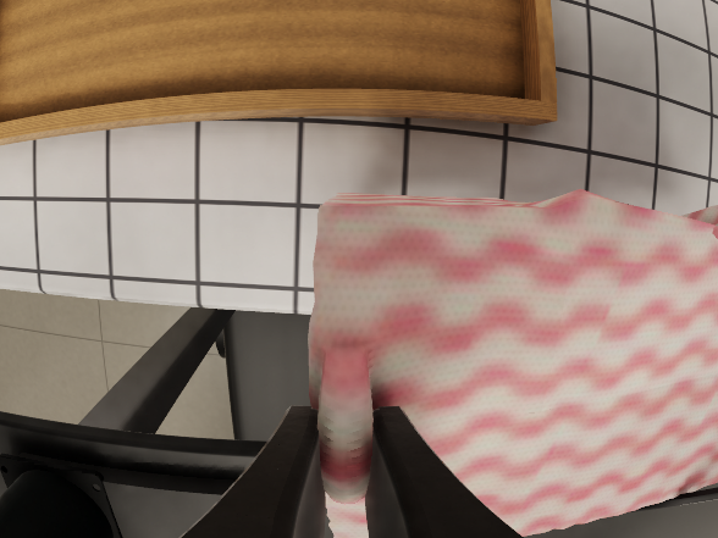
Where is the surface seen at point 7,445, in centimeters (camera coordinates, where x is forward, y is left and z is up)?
(20.3, 21.9, -11.3)

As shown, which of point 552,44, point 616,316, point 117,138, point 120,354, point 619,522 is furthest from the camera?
point 120,354

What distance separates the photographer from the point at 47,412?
1008mm

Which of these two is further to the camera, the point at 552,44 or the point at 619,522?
the point at 619,522

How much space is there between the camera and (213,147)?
19.0cm

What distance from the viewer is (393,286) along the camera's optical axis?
0.085 metres

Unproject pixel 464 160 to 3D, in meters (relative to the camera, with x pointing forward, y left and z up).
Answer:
(0.199, -0.049, 0.050)

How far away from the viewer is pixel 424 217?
0.284ft

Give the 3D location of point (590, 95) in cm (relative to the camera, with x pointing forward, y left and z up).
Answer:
(19.5, -11.9, 8.8)

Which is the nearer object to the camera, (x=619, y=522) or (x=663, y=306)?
(x=663, y=306)

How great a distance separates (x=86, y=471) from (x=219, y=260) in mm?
142

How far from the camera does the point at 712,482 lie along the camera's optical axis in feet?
0.386

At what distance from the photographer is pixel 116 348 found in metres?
0.980

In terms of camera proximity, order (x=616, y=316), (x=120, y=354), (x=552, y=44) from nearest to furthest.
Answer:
(x=616, y=316)
(x=552, y=44)
(x=120, y=354)

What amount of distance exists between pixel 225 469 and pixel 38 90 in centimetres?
21.9

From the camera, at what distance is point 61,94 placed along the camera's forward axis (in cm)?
17.1

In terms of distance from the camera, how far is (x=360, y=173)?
19.7cm

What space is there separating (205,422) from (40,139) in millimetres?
993

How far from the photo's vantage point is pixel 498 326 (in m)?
0.093

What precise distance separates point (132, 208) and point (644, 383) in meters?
0.217

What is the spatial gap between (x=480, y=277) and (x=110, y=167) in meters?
0.182

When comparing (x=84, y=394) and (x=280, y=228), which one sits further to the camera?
(x=84, y=394)

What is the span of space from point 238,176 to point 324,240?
0.124 metres
